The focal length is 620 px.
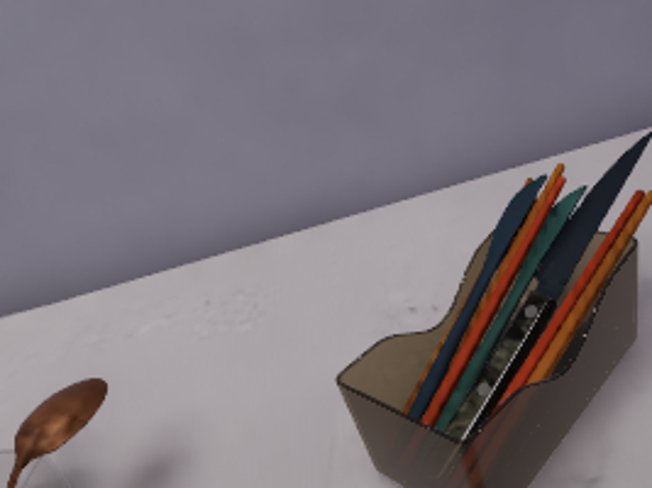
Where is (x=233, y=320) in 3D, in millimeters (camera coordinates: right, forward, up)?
(-72, 489, -63)

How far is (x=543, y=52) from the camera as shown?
1.756 ft

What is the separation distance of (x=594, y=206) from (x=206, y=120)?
347 mm

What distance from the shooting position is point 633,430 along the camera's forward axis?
293mm

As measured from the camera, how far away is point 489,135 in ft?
1.869

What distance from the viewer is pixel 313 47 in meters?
0.529

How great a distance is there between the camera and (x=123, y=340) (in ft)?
1.690

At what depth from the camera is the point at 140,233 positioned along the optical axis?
0.613 m

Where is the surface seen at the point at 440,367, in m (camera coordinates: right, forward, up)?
(0.063, 0.325, -0.067)

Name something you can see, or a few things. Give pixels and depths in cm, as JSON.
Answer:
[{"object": "utensil tray", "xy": [484, 484], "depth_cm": 25.1}]

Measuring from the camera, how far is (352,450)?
0.338 meters

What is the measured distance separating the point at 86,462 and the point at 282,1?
14.77 inches

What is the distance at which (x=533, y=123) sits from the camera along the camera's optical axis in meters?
0.565
